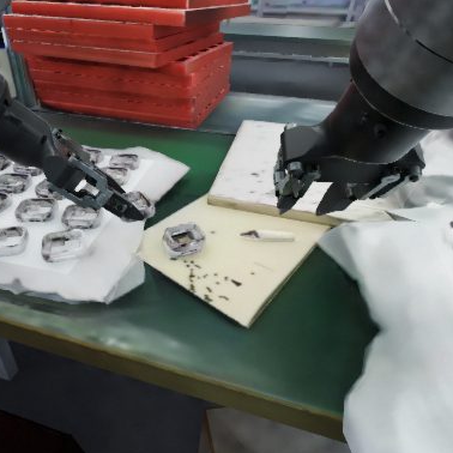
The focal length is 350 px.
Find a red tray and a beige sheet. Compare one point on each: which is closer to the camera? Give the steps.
Red tray: at (17, 8), depth ≈ 78.8 cm
Beige sheet: at (255, 279), depth ≈ 41.9 cm
Compare the depths: 41.9 < 78.8
Answer: beige sheet
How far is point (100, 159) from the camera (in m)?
0.593
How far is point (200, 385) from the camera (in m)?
0.319
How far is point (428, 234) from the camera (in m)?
0.393
